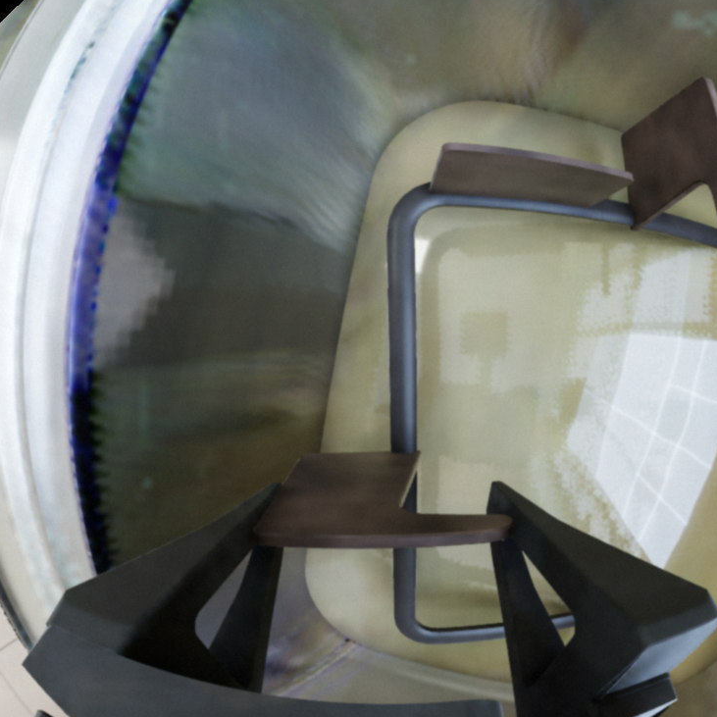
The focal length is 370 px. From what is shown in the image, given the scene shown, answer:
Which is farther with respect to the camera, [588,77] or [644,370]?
[644,370]

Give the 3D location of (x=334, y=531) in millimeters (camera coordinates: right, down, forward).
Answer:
(-6, 40, 81)

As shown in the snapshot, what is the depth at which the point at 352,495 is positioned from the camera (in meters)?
0.101

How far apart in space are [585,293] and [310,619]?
0.794 ft

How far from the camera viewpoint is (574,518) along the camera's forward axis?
0.150 metres

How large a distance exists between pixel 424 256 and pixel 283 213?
72 mm

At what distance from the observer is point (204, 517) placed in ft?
0.377

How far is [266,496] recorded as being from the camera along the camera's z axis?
0.096m

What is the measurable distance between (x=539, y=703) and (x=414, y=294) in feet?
0.430

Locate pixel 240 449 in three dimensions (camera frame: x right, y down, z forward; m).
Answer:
(-0.044, 0.033, 0.130)

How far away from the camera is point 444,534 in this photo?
77mm

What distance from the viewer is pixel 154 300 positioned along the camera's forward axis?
0.277 ft

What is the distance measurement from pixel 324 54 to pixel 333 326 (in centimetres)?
12.0

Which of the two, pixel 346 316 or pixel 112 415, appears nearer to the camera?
pixel 112 415

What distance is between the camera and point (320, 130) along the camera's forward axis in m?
0.125

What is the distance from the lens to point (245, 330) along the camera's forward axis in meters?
0.120

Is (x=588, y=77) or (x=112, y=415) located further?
(x=588, y=77)
